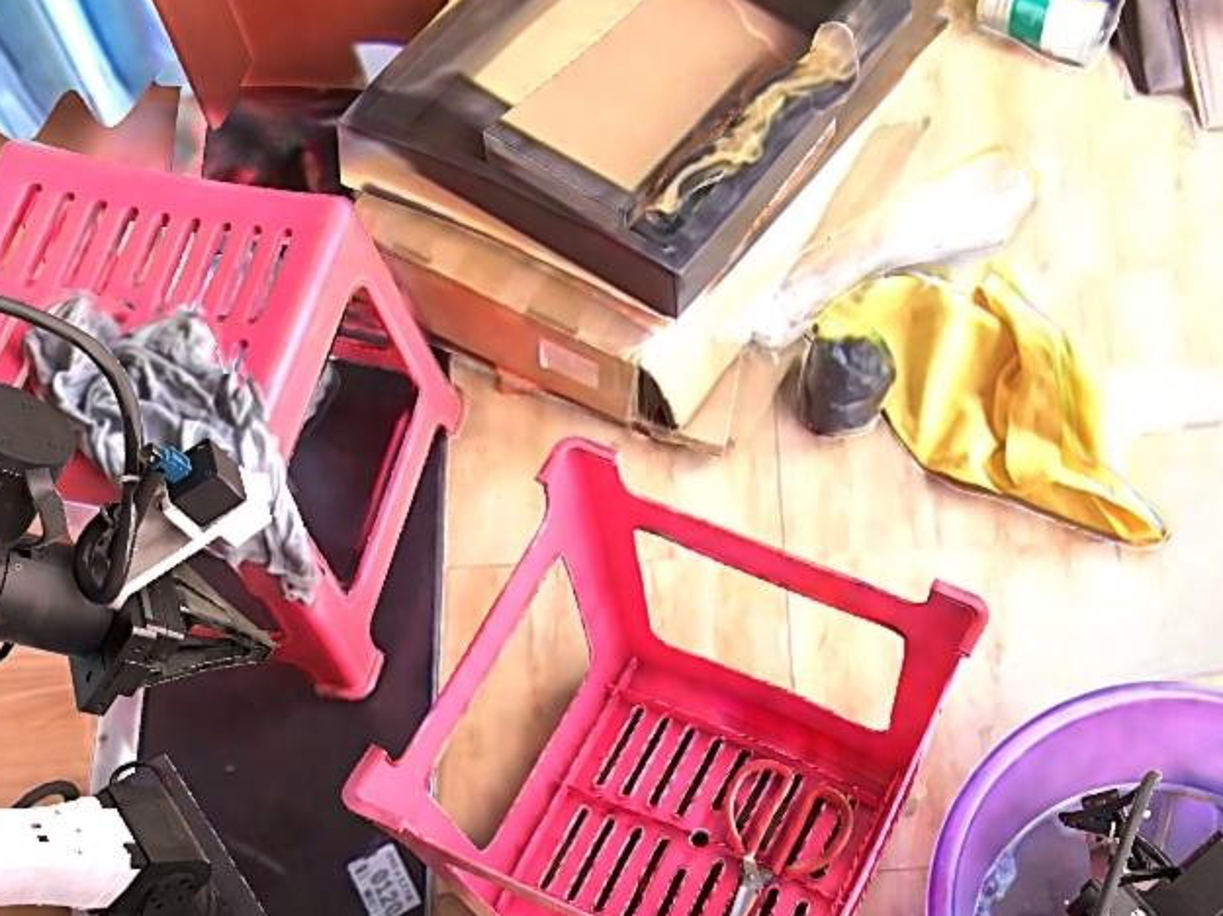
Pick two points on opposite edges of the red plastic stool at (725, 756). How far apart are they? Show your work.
True size ~ 32.5 cm
Endpoints: (471, 641), (891, 831)
Apparent size = sqrt((891 - 471)**2 + (831 - 641)**2) = 461 px
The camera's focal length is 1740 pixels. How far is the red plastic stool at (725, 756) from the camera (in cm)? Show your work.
Depth = focal length * true size / apparent size = 1740 * 32.5 / 461 = 122.7 cm
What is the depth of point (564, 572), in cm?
153.6
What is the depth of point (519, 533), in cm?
155.1
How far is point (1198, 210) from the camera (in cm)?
172.4
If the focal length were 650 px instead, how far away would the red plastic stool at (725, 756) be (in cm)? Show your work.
Depth = focal length * true size / apparent size = 650 * 32.5 / 461 = 45.8 cm
